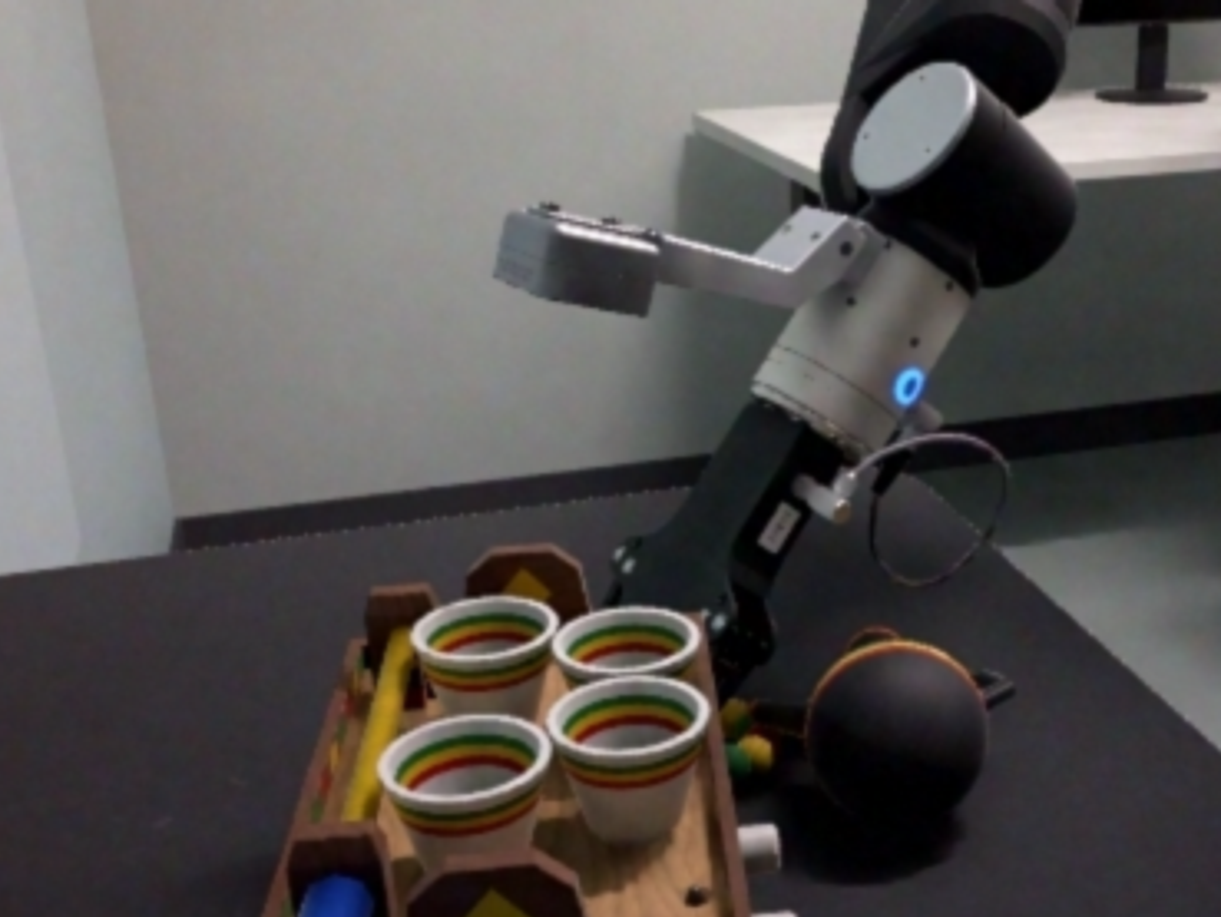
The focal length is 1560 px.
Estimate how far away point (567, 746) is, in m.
0.369
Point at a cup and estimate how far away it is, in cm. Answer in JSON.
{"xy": [471, 640], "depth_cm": 44.6}
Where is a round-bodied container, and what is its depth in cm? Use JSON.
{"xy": [871, 720], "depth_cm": 54.3}
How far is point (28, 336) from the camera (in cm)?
162.0
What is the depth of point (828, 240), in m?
0.571
